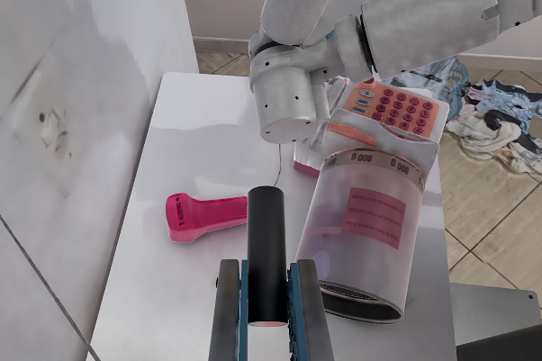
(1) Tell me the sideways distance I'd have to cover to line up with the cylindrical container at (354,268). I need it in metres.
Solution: Right by 0.094 metres
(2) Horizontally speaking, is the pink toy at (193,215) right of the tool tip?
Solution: No
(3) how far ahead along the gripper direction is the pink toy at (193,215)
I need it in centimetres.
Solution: 30.7 centimetres
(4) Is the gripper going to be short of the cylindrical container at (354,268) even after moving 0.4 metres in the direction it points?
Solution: No
